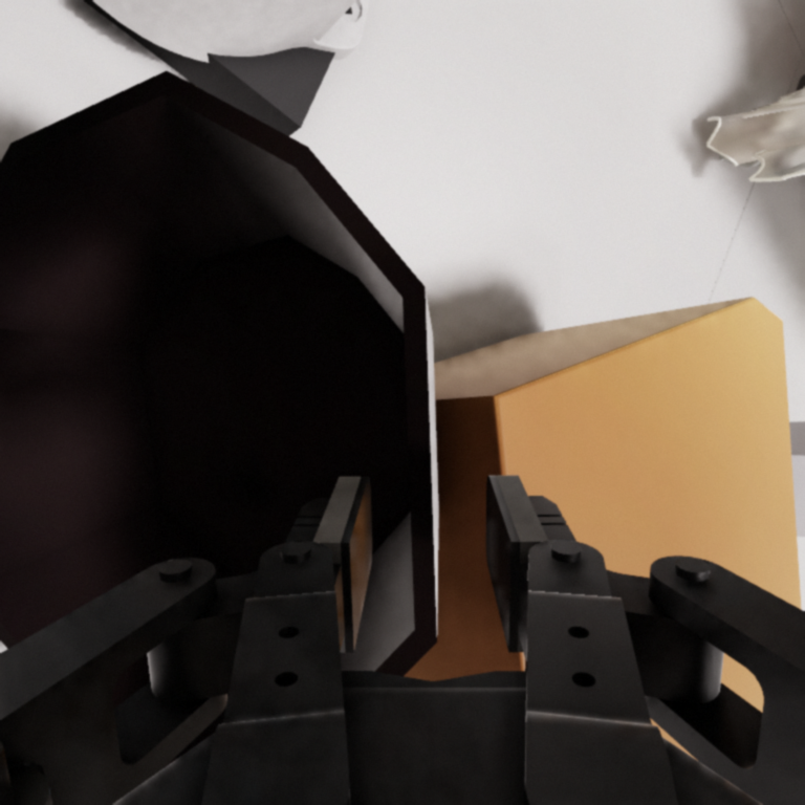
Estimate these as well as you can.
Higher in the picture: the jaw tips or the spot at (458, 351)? the spot at (458, 351)
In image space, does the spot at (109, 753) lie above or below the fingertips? below
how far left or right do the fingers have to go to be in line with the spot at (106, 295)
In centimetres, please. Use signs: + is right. -12.4
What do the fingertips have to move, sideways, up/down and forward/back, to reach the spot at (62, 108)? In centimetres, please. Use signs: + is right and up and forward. [-15.1, 11.4, 15.8]
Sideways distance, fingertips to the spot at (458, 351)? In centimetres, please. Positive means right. 2.1
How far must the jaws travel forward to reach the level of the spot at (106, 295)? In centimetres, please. 12.2
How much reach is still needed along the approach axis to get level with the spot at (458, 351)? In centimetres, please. 26.4
